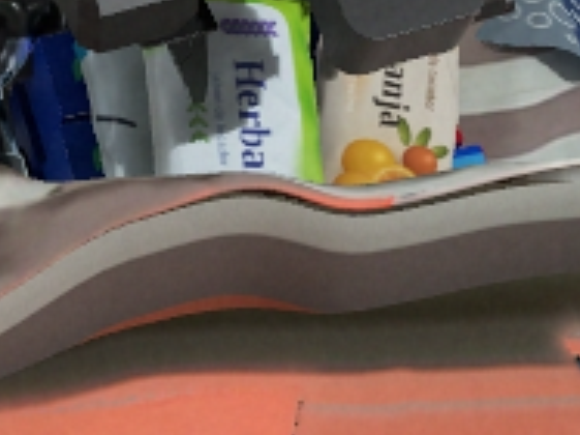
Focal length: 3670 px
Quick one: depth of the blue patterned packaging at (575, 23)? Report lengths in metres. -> I'd say 1.44m.
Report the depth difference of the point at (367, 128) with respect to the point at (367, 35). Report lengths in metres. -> Roughly 0.18m farther from the camera.
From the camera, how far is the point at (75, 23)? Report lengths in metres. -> I'd estimate 1.18m.
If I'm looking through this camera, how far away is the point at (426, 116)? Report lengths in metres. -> About 1.33m.
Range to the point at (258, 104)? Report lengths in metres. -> Estimated at 1.29m.
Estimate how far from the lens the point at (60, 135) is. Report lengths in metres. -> Close to 1.33m.
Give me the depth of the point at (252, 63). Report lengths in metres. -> Roughly 1.30m.
